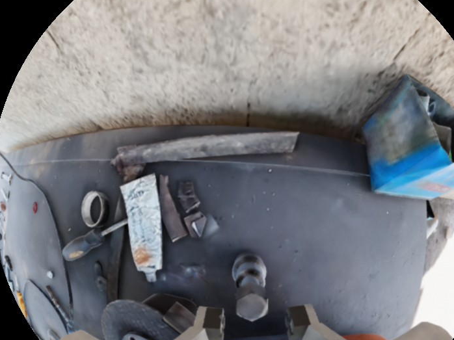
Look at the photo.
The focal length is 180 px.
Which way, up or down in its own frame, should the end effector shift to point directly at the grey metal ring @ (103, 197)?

up

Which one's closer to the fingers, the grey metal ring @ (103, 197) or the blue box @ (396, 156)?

the blue box

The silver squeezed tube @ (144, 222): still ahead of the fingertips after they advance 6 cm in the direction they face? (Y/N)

Y

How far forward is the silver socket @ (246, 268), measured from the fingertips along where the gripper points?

around 4.2 cm

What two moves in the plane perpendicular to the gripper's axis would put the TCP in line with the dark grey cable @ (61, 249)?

left by 32.8 cm / down by 4.8 cm

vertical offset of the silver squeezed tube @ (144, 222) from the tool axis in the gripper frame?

up by 1.5 cm

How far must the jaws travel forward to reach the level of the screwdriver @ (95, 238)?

around 7.8 cm

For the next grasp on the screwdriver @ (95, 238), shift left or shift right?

left

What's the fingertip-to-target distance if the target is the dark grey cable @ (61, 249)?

around 33.9 cm

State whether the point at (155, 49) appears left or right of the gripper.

left

